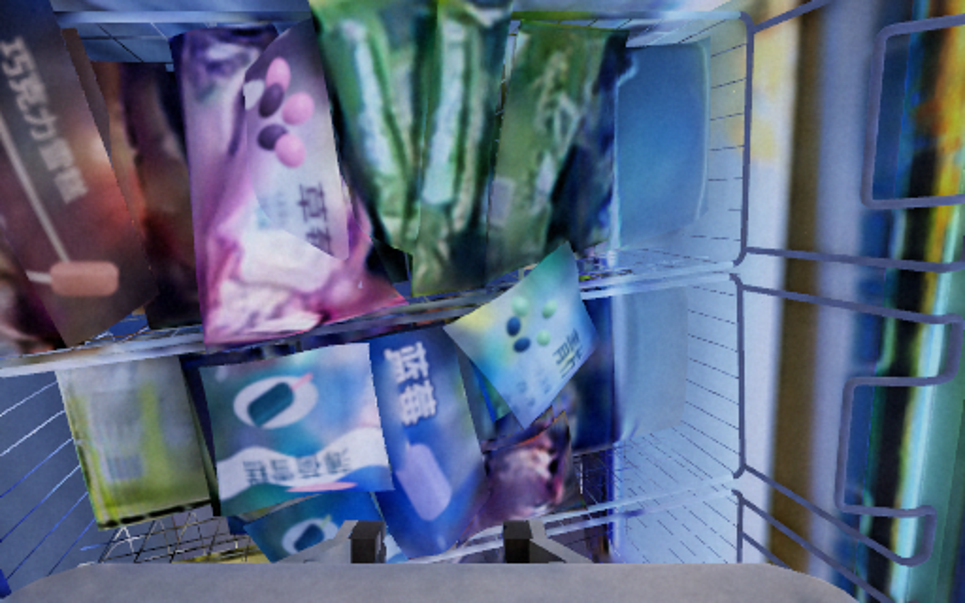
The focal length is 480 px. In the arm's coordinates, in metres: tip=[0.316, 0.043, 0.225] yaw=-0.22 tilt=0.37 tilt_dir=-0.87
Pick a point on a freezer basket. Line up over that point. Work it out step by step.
Freezer basket: pixel (881, 262)
Going straight down, the gripper lands at: (396, 398)
Offset right in the picture ≈ 0.277 m
Offset up in the picture ≈ 0.086 m
Picture right, in the arm's axes = (cos(yaw), sin(yaw)) = (cos(-0.22), sin(-0.22)) = (0.976, -0.218)
Picture up, in the arm's axes = (-sin(yaw), cos(yaw)) = (0.218, 0.976)
Move = offset right * picture right + offset up * picture up = 0.277 * (0.976, -0.218) + 0.086 * (0.218, 0.976) = (0.289, 0.024) m
Target = tip + move = (0.316, 0.043) + (0.289, 0.024) = (0.605, 0.067) m
Length of the move = sqrt(0.289^2 + 0.024^2) = 0.290 m
Lined up to begin with (within 0.02 m)? 0.290 >= 0.02, so no
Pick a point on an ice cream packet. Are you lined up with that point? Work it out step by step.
Ice cream packet: pixel (311, 406)
Going straight down, the gripper lands at: (396, 398)
Offset right in the picture ≈ -0.050 m
Offset up in the picture ≈ 0.007 m
Picture right, in the arm's axes = (cos(yaw), sin(yaw)) = (cos(-0.22), sin(-0.22)) = (0.976, -0.218)
Picture up, in the arm's axes = (-sin(yaw), cos(yaw)) = (0.218, 0.976)
Move = offset right * picture right + offset up * picture up = -0.050 * (0.976, -0.218) + 0.007 * (0.218, 0.976) = (-0.047, 0.018) m
Target = tip + move = (0.316, 0.043) + (-0.047, 0.018) = (0.269, 0.061) m
Length of the move = sqrt((-0.047)^2 + 0.018^2) = 0.050 m
Lined up (within 0.02 m)? 0.050 >= 0.02, so no
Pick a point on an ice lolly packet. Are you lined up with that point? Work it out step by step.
Ice lolly packet: pixel (539, 351)
Going straight down, the gripper lands at: (396, 398)
Offset right in the picture ≈ 0.090 m
Offset up in the picture ≈ 0.027 m
Picture right, in the arm's axes = (cos(yaw), sin(yaw)) = (cos(-0.22), sin(-0.22)) = (0.976, -0.218)
Picture up, in the arm's axes = (-sin(yaw), cos(yaw)) = (0.218, 0.976)
Move = offset right * picture right + offset up * picture up = 0.090 * (0.976, -0.218) + 0.027 * (0.218, 0.976) = (0.094, 0.007) m
Target = tip + move = (0.316, 0.043) + (0.094, 0.007) = (0.410, 0.050) m
Length of the move = sqrt(0.094^2 + 0.007^2) = 0.094 m
Lined up (within 0.02 m)? 0.094 >= 0.02, so no
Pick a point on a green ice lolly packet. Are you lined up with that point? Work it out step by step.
Green ice lolly packet: pixel (464, 149)
Going straight down, the gripper lands at: (396, 398)
Offset right in the picture ≈ 0.051 m
Offset up in the picture ≈ 0.154 m
Picture right, in the arm's axes = (cos(yaw), sin(yaw)) = (cos(-0.22), sin(-0.22)) = (0.976, -0.218)
Picture up, in the arm's axes = (-sin(yaw), cos(yaw)) = (0.218, 0.976)
Move = offset right * picture right + offset up * picture up = 0.051 * (0.976, -0.218) + 0.154 * (0.218, 0.976) = (0.083, 0.139) m
Target = tip + move = (0.316, 0.043) + (0.083, 0.139) = (0.399, 0.182) m
Length of the move = sqrt(0.083^2 + 0.139^2) = 0.162 m
Lined up (within 0.02 m)? 0.162 >= 0.02, so no
